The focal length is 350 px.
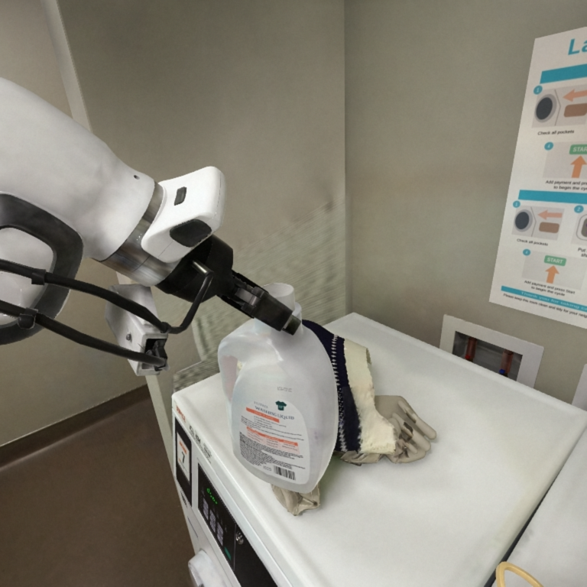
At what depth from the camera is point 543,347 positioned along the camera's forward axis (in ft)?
2.938

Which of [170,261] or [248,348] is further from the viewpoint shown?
[248,348]

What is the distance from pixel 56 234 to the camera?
0.241 m

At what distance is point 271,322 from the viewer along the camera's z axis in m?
0.363

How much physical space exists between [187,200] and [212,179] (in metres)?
0.028

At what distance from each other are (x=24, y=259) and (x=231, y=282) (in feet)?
0.549

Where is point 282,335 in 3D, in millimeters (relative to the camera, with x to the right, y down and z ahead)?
(-14, 51, 429)

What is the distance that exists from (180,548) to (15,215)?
1.888 m

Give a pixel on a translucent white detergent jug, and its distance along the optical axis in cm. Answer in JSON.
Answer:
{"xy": [279, 452], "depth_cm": 47.6}

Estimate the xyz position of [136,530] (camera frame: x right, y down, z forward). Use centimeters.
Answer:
(-77.0, 115.9, 170.4)

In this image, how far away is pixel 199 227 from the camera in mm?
278

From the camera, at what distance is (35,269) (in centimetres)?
14.3

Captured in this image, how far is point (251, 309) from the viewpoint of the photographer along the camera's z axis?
33.8cm

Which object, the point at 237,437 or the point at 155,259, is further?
the point at 237,437

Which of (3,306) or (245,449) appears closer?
(3,306)

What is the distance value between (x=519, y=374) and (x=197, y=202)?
1.026m

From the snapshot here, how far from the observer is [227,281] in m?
0.347

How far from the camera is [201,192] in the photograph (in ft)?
0.926
